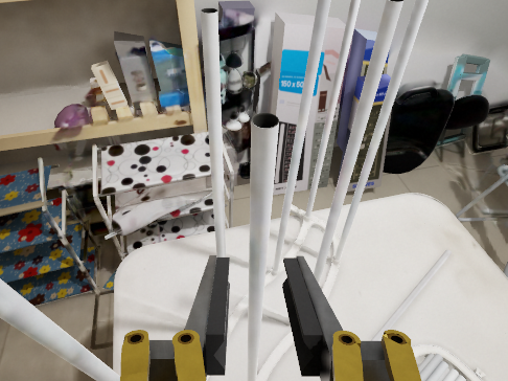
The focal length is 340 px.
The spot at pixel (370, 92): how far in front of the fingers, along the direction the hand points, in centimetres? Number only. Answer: 11.4
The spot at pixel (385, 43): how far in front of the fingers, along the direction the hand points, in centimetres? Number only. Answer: 9.5
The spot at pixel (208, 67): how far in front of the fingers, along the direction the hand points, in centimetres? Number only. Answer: 8.7
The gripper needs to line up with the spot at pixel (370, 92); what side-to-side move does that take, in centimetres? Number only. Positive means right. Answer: +9.9
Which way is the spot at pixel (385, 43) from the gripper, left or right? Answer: right
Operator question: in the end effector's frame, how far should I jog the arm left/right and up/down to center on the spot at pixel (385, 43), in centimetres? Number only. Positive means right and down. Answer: (+9.9, -13.9)
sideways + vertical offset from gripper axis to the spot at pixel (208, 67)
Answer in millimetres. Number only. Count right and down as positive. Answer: (-33, -121)
